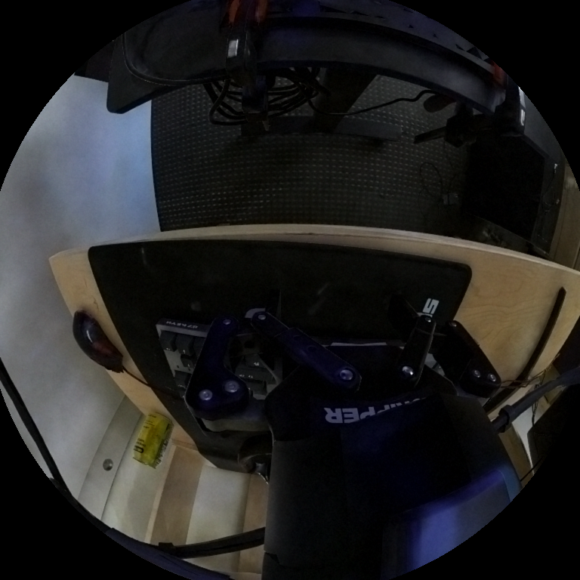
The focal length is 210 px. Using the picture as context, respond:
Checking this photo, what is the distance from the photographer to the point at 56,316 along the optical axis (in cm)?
34.1

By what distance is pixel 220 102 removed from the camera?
16.1 cm

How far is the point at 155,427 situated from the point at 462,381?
0.49 metres

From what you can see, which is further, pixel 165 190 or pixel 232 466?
pixel 165 190

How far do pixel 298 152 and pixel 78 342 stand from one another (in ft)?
2.94

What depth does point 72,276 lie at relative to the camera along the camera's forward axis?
0.578ft

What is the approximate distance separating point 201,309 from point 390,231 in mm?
179

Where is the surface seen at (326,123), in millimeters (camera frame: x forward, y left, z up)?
(519, -117, 530)

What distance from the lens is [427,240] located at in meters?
0.14

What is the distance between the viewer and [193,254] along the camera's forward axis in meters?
0.15

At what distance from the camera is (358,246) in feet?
0.49

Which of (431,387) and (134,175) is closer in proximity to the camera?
(431,387)

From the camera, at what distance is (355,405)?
6.4 cm

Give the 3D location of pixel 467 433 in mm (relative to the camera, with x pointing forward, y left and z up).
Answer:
(26, -37, -30)

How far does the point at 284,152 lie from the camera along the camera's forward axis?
0.73m

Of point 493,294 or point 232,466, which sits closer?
point 493,294

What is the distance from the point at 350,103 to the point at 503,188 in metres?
0.73
